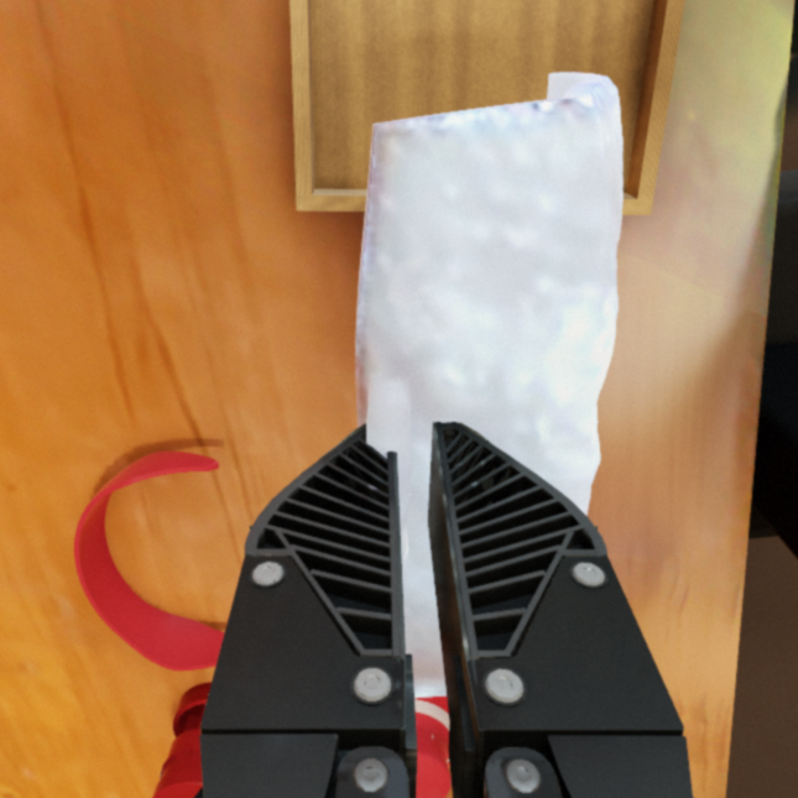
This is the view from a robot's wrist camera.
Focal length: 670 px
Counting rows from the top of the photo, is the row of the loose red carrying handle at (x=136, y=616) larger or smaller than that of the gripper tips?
larger
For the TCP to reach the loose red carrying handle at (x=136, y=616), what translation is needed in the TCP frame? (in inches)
left: 6.5 inches, then down: 10.6 inches, then forward: 8.8 inches
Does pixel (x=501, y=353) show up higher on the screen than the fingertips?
yes
